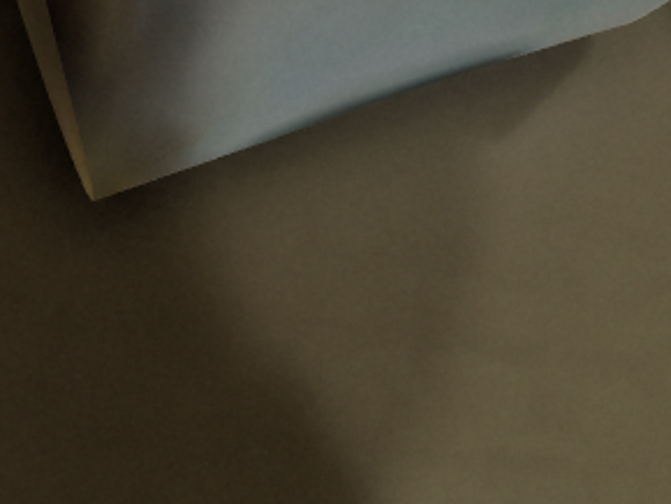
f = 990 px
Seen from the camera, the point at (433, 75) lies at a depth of 13.1 cm.
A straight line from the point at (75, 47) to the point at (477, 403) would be 7.3 cm long.
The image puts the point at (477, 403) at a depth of 13.8 cm.
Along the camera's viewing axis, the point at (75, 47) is 10.0 cm out.
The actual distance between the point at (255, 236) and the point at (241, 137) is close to 1.6 cm.
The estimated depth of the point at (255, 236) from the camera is 12.8 cm.
